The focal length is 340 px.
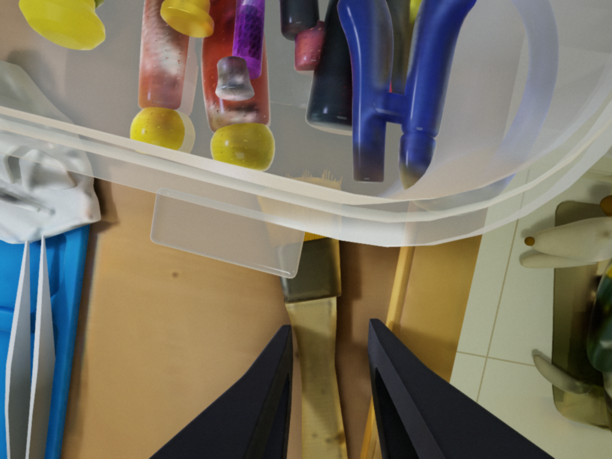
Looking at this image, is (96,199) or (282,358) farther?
(96,199)

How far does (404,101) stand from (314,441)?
0.362 feet

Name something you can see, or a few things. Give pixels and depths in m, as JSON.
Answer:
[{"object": "metal tweezers", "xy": [20, 431], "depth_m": 0.119}]

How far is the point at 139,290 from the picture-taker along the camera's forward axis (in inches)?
4.73

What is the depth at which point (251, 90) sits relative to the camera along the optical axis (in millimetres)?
89

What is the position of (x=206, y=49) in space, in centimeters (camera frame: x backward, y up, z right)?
(-9.7, 5.1, -2.9)

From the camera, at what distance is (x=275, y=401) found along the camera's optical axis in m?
0.079

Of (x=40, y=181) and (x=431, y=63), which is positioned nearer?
(x=431, y=63)

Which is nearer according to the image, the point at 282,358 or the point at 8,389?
the point at 282,358

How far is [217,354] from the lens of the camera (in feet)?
0.397

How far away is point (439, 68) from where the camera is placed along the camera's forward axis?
74 millimetres

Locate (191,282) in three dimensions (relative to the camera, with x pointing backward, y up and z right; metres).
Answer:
(-0.119, -0.019, -0.040)

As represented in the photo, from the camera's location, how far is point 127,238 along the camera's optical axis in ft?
0.390

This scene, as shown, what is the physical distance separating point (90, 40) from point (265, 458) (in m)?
0.128

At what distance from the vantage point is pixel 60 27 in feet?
0.308

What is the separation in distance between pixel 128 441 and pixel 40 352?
0.149ft

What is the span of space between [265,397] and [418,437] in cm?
3.0

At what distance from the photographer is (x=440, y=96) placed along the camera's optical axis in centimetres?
7.6
